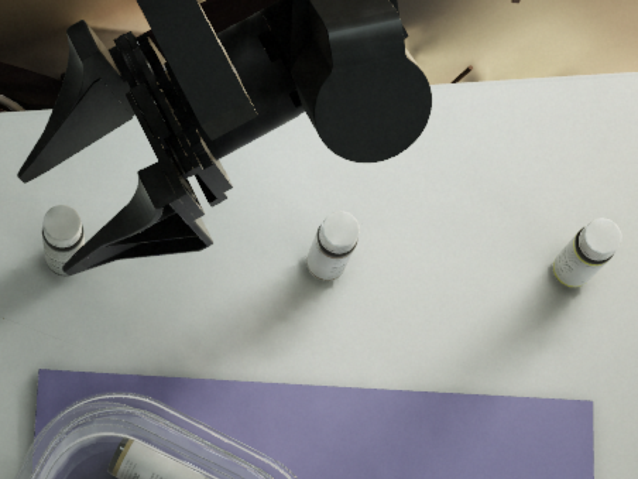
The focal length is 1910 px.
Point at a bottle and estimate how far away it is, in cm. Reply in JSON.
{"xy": [568, 263], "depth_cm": 110.8}
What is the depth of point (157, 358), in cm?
112.4
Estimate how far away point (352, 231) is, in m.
1.06
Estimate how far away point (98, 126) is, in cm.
102.7
